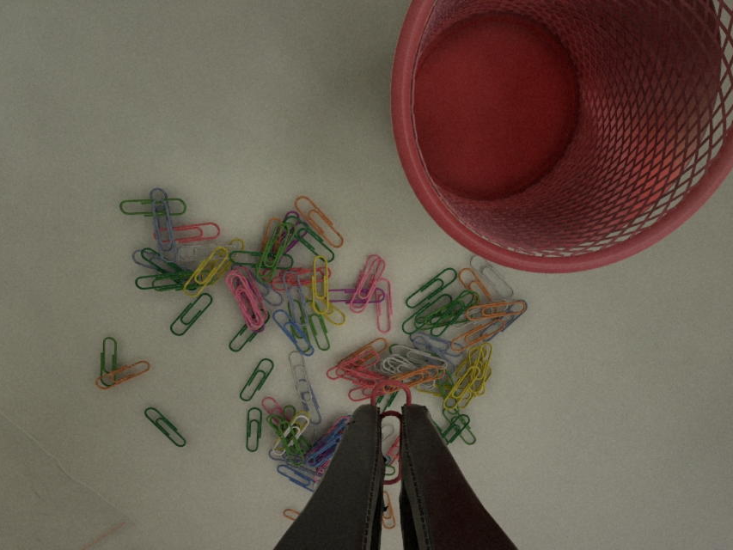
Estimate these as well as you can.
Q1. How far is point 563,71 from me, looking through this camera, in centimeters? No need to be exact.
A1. approximately 18 cm

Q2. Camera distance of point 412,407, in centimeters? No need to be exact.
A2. approximately 9 cm

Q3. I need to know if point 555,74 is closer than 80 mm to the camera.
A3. no

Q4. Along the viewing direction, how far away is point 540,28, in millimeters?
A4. approximately 177 mm

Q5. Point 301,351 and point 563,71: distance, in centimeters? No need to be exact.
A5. approximately 18 cm

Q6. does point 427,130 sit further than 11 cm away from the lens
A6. yes

